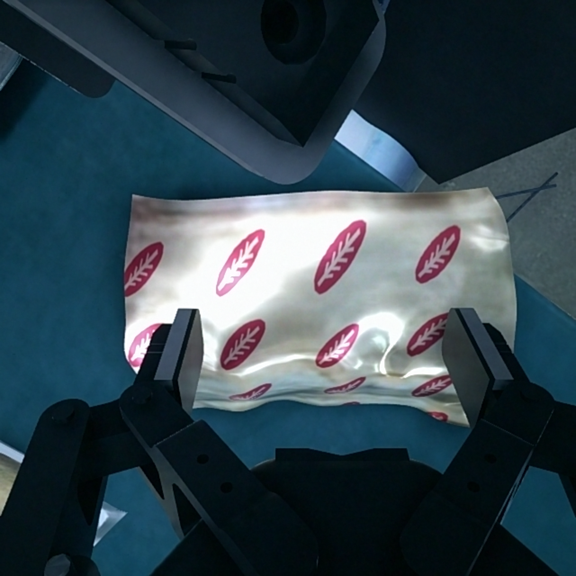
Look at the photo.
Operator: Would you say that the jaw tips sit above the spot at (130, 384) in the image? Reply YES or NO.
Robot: YES.
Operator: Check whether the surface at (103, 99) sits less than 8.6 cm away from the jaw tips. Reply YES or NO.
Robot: NO
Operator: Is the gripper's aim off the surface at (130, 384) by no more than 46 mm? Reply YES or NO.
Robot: NO
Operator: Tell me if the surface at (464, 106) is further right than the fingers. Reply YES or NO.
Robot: YES
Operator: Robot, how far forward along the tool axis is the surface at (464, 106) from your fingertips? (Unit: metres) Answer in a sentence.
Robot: To be level with the surface at (464, 106), the gripper must still advance 0.24 m.
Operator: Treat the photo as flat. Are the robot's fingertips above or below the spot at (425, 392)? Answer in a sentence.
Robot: In the photo, the robot's fingertips are above the spot at (425, 392).
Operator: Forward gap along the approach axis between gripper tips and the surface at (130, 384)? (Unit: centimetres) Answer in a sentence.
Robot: The forward offset of the surface at (130, 384) from the gripper's fingertips along the gripper's pointing direction is 2 cm.
